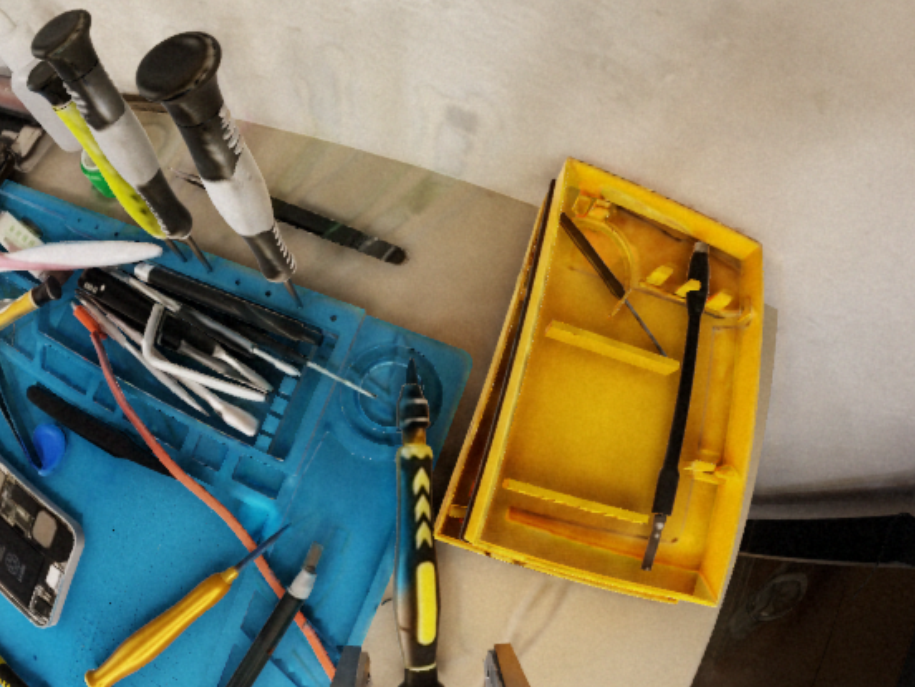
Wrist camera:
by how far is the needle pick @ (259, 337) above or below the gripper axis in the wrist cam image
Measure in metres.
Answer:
up 0.089 m
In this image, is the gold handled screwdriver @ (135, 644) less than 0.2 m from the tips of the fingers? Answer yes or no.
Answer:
yes
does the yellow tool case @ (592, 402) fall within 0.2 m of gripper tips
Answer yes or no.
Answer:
yes
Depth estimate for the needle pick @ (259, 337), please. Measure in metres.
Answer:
around 0.194 m
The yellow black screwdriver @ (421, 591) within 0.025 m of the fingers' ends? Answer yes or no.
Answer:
no
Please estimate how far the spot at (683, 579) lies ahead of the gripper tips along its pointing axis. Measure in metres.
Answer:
around 0.038 m
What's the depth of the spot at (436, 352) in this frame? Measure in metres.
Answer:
around 0.197 m
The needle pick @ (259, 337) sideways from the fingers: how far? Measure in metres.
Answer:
left 0.066 m
